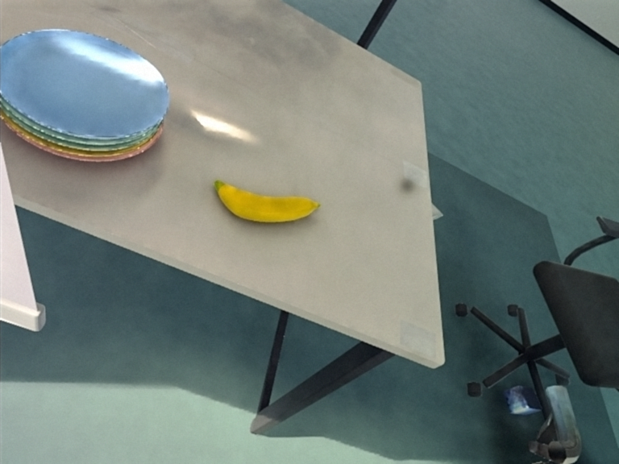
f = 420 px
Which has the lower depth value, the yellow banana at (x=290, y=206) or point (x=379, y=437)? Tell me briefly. The yellow banana at (x=290, y=206) is closer to the camera.
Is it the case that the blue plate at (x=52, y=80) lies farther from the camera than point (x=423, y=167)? No
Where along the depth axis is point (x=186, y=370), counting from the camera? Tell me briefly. The depth is 1187 millimetres.
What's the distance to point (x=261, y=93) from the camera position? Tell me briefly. I'd say 766 millimetres.
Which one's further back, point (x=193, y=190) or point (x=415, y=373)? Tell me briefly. Point (x=415, y=373).
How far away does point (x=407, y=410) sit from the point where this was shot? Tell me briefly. Roughly 1434 millimetres from the viewpoint.
